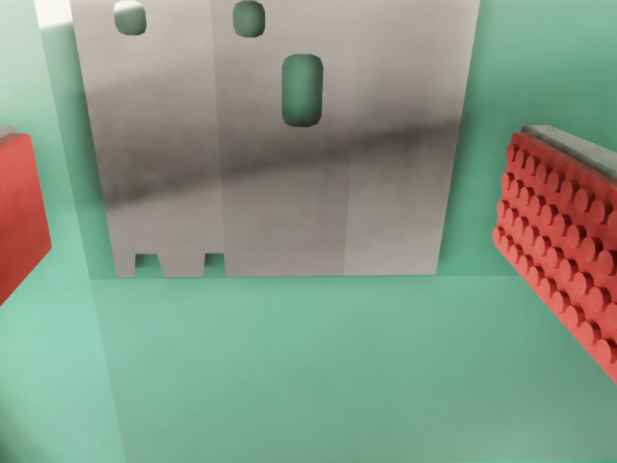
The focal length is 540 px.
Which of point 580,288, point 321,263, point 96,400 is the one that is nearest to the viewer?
point 580,288

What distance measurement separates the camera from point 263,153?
106mm

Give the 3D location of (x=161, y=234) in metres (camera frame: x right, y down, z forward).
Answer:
(-0.031, 0.001, 0.113)

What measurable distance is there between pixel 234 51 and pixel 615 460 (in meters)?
0.158

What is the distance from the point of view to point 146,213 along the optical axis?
11.0cm

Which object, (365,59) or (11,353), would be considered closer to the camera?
(365,59)

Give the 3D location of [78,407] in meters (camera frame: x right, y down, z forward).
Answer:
(-0.060, 0.046, 0.140)

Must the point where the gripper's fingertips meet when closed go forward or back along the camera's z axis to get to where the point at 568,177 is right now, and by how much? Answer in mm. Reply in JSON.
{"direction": "back", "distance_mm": 30}

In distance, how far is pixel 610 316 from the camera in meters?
0.065

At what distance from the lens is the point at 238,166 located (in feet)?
0.350

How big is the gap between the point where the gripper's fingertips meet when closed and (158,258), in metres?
0.032

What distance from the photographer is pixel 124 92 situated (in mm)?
99

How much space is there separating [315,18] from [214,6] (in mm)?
17

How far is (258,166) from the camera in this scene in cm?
10.7

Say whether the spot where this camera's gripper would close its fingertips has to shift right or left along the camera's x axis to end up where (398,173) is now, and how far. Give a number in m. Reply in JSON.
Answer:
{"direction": "right", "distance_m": 0.025}

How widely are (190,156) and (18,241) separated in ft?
0.114

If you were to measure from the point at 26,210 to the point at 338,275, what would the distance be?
6.4 centimetres

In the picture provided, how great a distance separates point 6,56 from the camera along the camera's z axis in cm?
9.8

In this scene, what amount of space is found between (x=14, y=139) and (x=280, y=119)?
4.6 cm

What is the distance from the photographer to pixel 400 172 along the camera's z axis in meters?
0.109

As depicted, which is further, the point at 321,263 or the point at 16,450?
the point at 16,450

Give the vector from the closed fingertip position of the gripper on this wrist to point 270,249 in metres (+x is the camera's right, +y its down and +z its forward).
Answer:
(-0.001, 0.015, 0.010)

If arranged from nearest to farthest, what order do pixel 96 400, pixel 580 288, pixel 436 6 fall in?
pixel 580 288 < pixel 436 6 < pixel 96 400

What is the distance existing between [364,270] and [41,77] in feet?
0.248

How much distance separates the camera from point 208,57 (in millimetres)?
97

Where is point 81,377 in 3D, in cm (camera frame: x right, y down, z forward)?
(-5.7, 3.7, 13.5)

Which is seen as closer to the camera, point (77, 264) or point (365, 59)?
point (365, 59)
